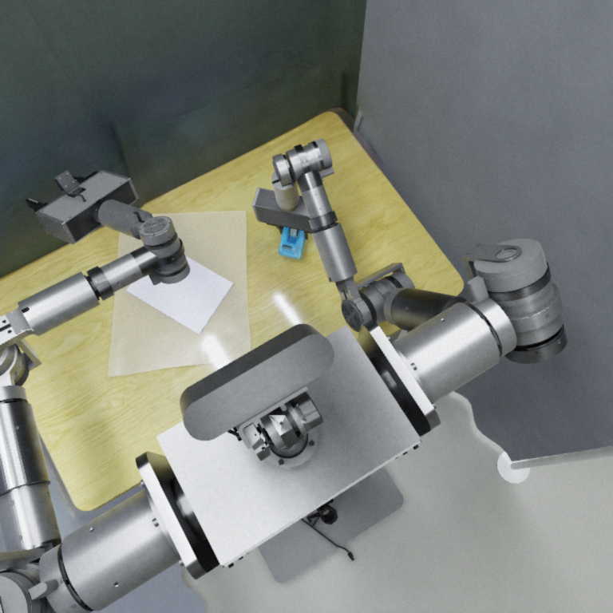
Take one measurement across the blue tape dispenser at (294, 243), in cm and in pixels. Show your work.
Real size: about 5.5 cm
Edge pixels: (281, 240), (303, 245)
Apparent size = sqrt((303 - 281)^2 + (245 - 240)^2) = 23 px
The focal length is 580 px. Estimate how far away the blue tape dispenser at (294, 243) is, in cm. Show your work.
Distance = focal length * real size / apparent size = 580 * 5.5 / 23 = 138.7 cm
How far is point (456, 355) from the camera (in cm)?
76.9
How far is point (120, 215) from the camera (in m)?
0.939
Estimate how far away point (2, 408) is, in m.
0.838
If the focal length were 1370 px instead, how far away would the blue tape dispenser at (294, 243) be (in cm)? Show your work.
Distance = focal length * real size / apparent size = 1370 * 5.5 / 23 = 327.6 cm
